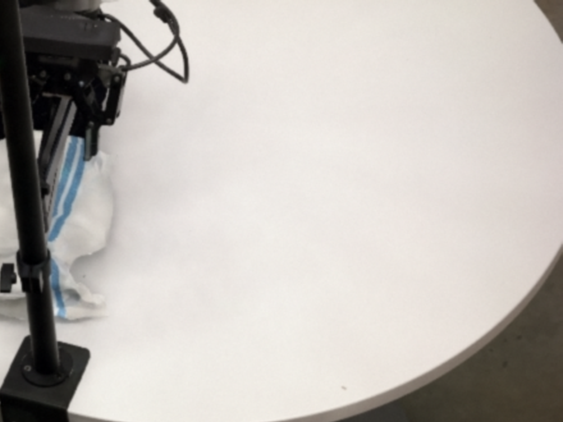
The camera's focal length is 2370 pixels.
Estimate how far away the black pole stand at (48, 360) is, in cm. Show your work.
True size: about 7.9 cm
Edge pixels: (16, 352), (85, 370)
Size in pixels = sqrt((85 - 16)^2 + (370 - 352)^2) = 71 px
Distance from the camera = focal length * true size / size in pixels = 2370 * 7.9 / 71 = 263.7 cm
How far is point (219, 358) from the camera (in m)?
2.543
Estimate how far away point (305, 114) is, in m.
2.776
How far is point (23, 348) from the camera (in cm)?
255.4
